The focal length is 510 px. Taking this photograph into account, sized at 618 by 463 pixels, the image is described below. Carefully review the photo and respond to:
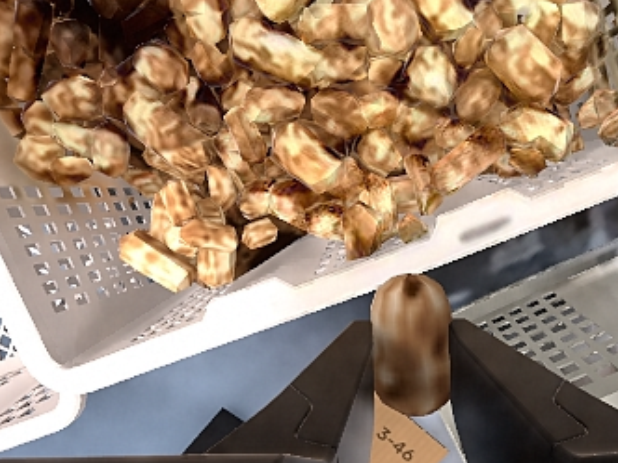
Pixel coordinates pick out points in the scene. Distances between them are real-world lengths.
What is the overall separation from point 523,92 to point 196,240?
0.17 metres

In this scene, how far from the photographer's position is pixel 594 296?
1.124 ft

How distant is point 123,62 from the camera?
314 mm

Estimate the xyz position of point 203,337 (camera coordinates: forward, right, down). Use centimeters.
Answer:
(25.6, -5.1, 5.4)

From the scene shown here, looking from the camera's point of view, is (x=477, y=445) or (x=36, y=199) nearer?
(x=477, y=445)

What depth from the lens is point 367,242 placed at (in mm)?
250

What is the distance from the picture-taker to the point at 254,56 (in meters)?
0.30

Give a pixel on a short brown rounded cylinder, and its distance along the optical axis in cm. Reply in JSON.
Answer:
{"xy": [414, 391], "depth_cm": 9.8}

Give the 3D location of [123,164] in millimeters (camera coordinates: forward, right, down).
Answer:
(311, -103, -36)

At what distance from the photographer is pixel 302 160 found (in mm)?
267

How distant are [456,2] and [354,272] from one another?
15.0cm

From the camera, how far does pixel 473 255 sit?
0.40 meters

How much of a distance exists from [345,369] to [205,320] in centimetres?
18.5

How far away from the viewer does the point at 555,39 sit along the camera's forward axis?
0.864 feet

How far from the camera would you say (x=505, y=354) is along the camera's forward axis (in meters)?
0.08

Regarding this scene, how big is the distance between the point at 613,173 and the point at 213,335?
0.20 meters
